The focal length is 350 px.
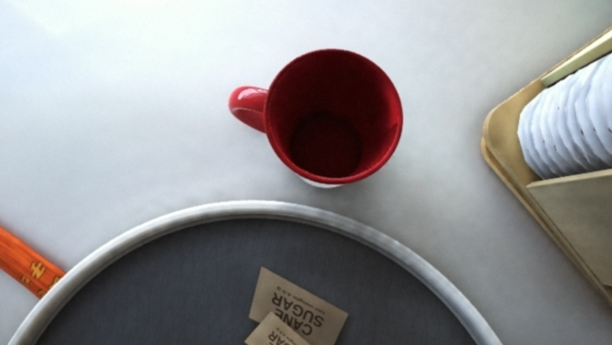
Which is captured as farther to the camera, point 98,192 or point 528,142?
point 98,192

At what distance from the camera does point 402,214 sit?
0.319 meters

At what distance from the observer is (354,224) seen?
11.23 inches

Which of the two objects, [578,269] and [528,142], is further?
[578,269]

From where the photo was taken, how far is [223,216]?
0.299 meters

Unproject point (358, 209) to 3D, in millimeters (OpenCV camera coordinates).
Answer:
(48, 34, 320)

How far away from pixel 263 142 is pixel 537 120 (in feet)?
0.740

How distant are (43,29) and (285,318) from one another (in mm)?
372

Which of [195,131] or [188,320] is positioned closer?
[188,320]

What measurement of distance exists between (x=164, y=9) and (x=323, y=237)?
277 millimetres

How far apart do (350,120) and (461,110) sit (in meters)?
0.107

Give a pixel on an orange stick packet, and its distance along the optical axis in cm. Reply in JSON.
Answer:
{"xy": [18, 262], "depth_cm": 30.8}

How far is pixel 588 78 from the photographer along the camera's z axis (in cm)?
22.9

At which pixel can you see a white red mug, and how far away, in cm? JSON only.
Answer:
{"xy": [309, 112], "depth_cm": 31.5}

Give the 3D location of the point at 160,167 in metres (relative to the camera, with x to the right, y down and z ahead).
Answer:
(-0.139, -0.005, 0.327)

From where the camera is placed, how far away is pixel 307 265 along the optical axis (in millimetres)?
293

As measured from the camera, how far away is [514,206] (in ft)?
1.045

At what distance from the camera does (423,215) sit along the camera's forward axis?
0.318 metres

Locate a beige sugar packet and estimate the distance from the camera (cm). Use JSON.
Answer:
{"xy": [326, 326], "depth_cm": 28.4}

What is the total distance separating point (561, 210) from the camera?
27.0cm
